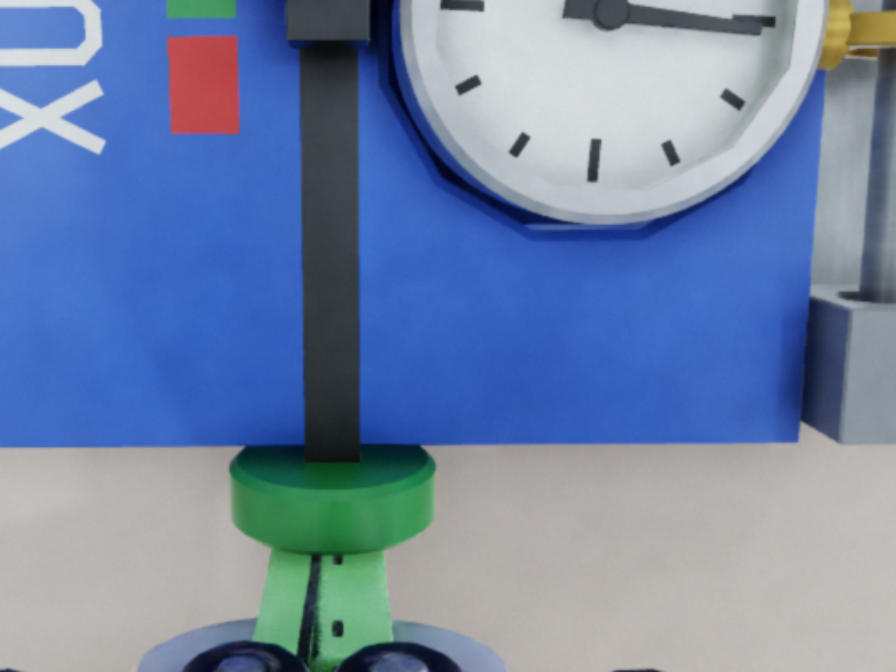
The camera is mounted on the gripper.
Query: Up or down, in the image from the gripper's camera, to point the fingers at pixel (x=36, y=609)? Reply in plain English.
Result: Go down to aim at pixel (x=36, y=609).
Query: How far does the hand need to go straight ahead to be even with pixel (x=36, y=609)? (in mm) Reply in plain English.
Result: I'd say 38 mm.
Query: From the wrist camera, does pixel (x=36, y=609) show up left or right of the gripper? Reply in plain English.
Result: Left, as far as I can tell.
